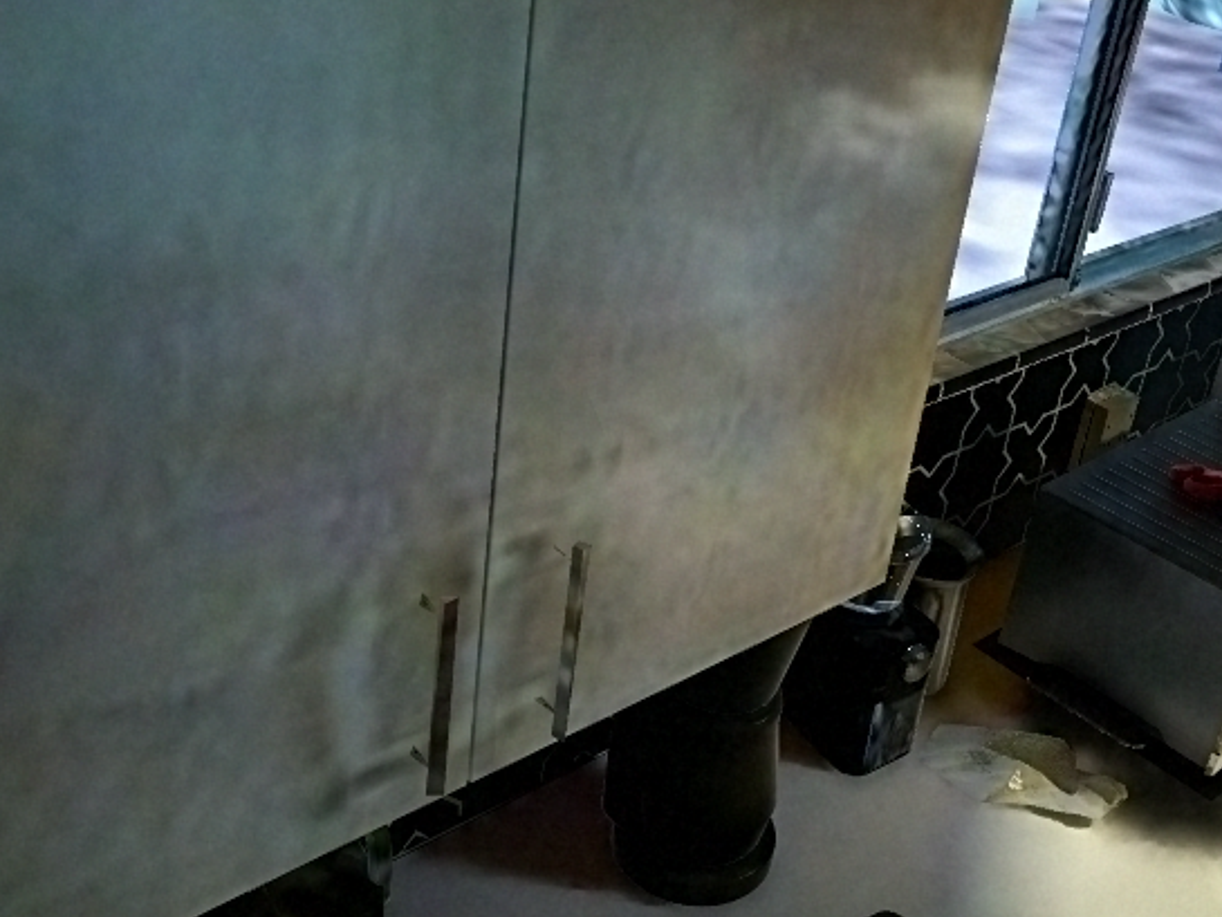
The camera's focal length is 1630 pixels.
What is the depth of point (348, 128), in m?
0.80
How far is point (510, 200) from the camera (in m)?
0.90
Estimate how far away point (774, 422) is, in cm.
116.1
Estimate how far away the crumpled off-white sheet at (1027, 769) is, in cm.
179.5
